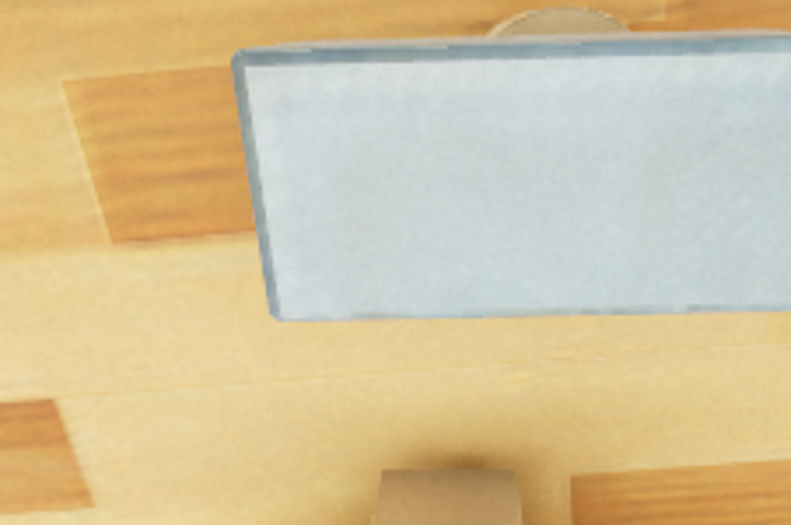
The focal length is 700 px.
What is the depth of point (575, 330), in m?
0.14
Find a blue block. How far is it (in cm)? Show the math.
Position in the image: (435, 159)
Edge pixels: (548, 35), (556, 314)
Size in the image = √((556 - 548)² + (314 - 35)²) = 279 px
True size ≈ 2.8 cm
Depth = focal length · true size / size in the image = 700 · 2.8 / 279 = 7.0 cm
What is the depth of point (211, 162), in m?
0.13
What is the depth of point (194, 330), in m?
0.14
